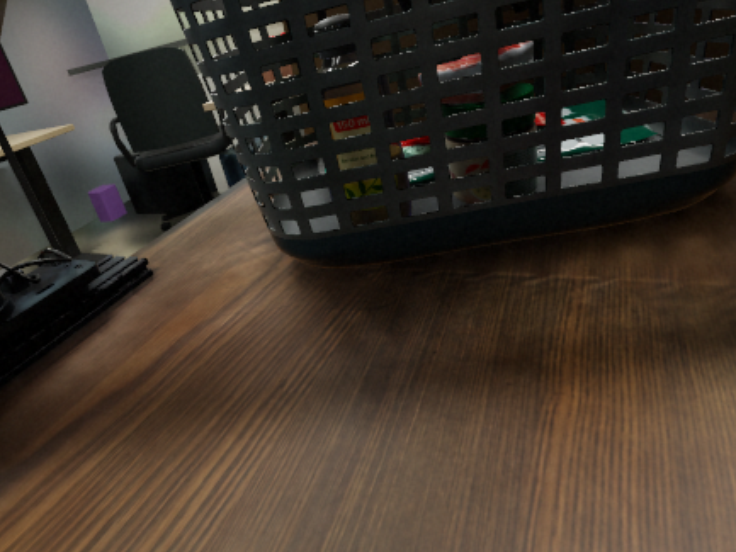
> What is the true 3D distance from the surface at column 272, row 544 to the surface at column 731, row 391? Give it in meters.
0.213 m
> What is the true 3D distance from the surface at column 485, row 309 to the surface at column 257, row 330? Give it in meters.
0.156 m
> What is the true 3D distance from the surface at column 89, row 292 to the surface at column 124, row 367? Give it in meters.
0.119 m
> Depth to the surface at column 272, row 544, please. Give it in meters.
0.212 m
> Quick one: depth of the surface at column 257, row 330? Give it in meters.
0.343 m
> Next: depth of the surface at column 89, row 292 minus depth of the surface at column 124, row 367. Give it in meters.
0.074 m
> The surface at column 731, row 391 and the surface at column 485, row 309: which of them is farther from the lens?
the surface at column 485, row 309
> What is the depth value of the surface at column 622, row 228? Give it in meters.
0.376 m
